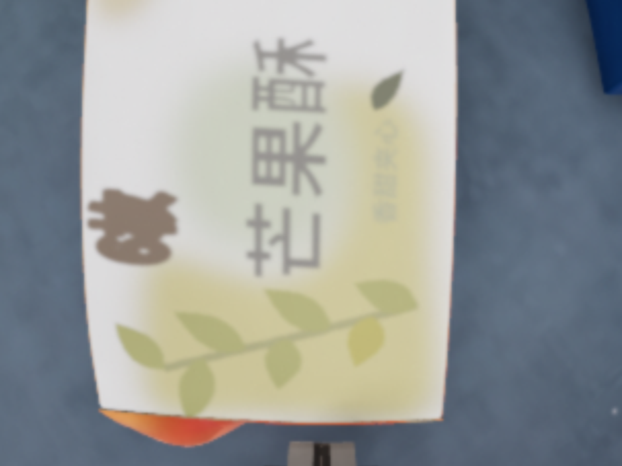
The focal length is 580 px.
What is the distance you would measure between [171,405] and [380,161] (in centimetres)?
8.0

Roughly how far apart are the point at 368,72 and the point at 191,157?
0.148 ft

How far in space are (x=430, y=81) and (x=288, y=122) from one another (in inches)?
1.34

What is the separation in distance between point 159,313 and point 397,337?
0.06 m

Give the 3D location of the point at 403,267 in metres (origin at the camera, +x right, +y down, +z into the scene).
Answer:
(0.021, 0.008, 0.134)

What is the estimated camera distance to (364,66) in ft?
0.42

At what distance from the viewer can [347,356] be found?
137 millimetres

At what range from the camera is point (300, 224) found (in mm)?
133

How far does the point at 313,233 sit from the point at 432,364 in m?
0.04

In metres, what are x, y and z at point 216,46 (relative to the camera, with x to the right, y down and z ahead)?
(-0.022, -0.043, 0.127)

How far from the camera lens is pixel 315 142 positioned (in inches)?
5.12

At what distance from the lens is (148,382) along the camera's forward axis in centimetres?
13.9

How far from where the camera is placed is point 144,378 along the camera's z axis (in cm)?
13.9

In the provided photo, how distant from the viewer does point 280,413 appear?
0.458 feet

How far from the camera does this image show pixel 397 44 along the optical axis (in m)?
0.13

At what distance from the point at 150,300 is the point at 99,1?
0.243 feet

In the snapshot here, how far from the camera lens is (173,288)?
0.14 metres

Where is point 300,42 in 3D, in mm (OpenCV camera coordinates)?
(-2, -43, 127)
